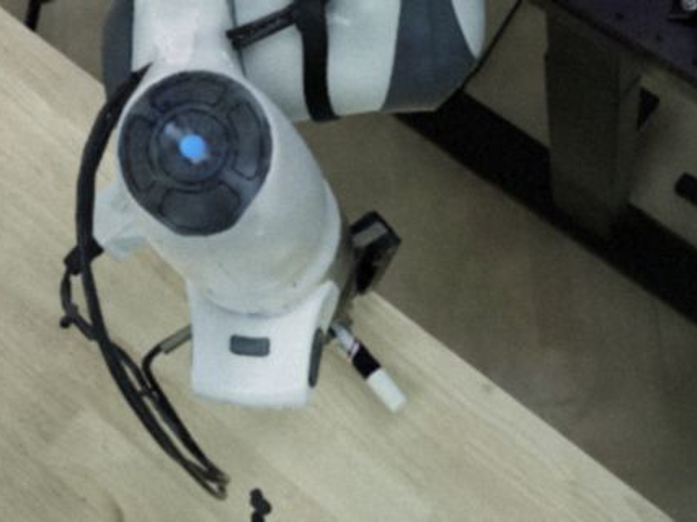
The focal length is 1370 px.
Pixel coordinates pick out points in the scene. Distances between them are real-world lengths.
The spot at [2, 462] and the spot at [230, 473] sit about 16.7 cm from each other.
The vector from the spot at [454, 356] to the spot at [356, 108] has a length of 31.5 cm.
Going straight from the spot at [660, 88] to the spot at [67, 411] covers 99.1 cm.
Comparing the spot at [519, 447] and the spot at [660, 88], the more distant object is the spot at [660, 88].
